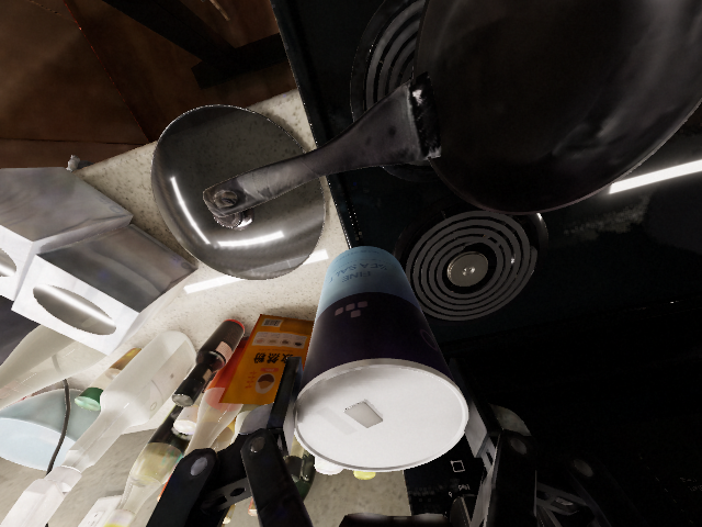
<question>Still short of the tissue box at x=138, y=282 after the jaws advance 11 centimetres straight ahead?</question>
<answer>Yes</answer>
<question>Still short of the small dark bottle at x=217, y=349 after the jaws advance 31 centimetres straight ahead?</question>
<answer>No</answer>
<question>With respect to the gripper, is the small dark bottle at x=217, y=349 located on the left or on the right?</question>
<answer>Pretty sure it's left.</answer>
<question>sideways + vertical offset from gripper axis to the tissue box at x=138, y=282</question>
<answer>It's 31.2 centimetres left and 5.0 centimetres down in the gripper's frame.</answer>
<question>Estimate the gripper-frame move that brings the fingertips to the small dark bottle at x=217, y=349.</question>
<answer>Measured from the fingertips in gripper coordinates, the small dark bottle at x=217, y=349 lies 24.5 centimetres left, 19.2 centimetres down and 18.2 centimetres forward.</answer>
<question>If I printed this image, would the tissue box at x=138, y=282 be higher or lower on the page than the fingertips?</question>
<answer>In the image, the tissue box at x=138, y=282 appears higher than the fingertips.</answer>
